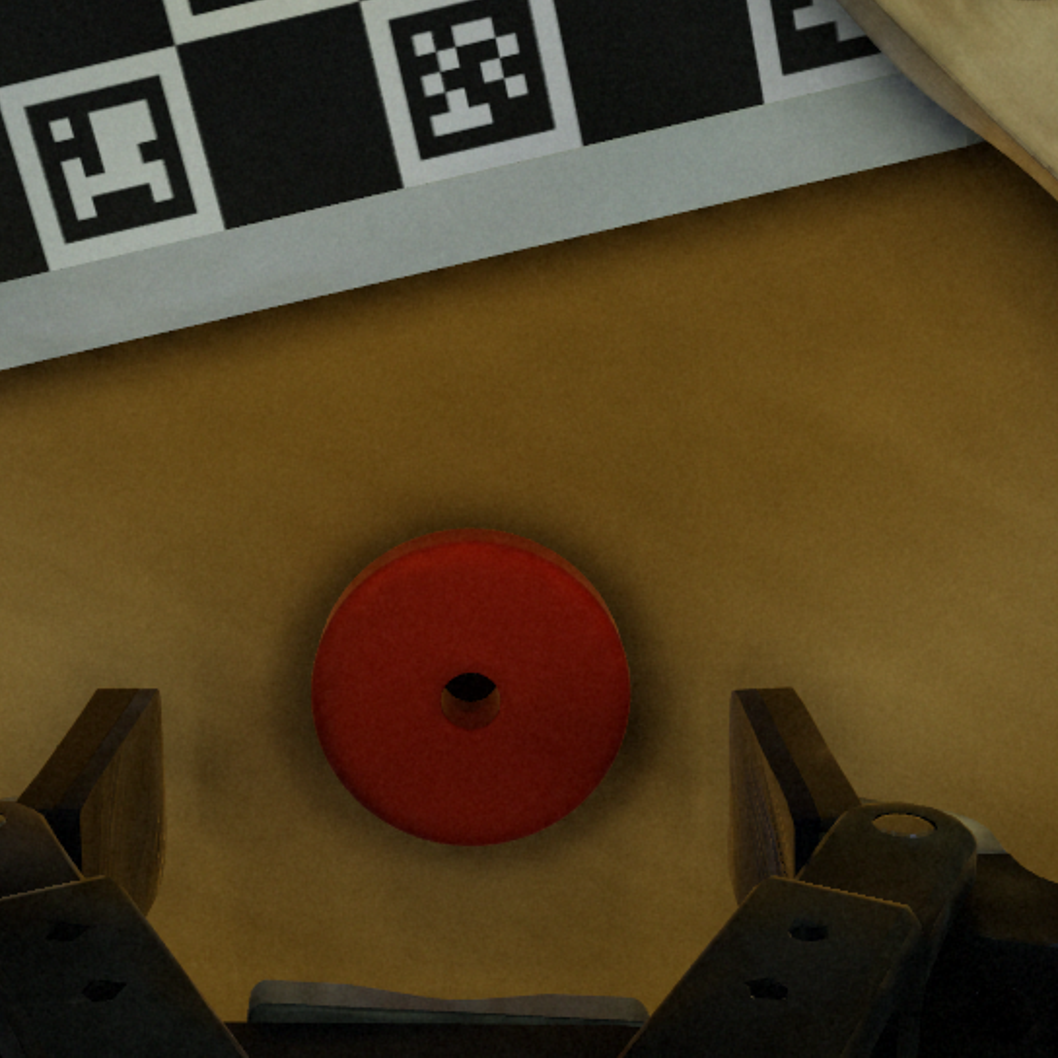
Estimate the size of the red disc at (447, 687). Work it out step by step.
Actual size ≈ 3.7 cm
Edge pixels: (311, 687), (630, 687)
Size in the image = 630 − 311 = 319 px
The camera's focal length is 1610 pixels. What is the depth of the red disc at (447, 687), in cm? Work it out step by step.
Depth = focal length × actual size / size in the image = 1610 × 3.7 / 319 = 18.7 cm
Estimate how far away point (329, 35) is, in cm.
17.1
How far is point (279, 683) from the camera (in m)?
0.195
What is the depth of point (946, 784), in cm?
19.8
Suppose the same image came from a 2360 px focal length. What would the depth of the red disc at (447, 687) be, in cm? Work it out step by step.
Depth = focal length × actual size / size in the image = 2360 × 3.7 / 319 = 27.4 cm
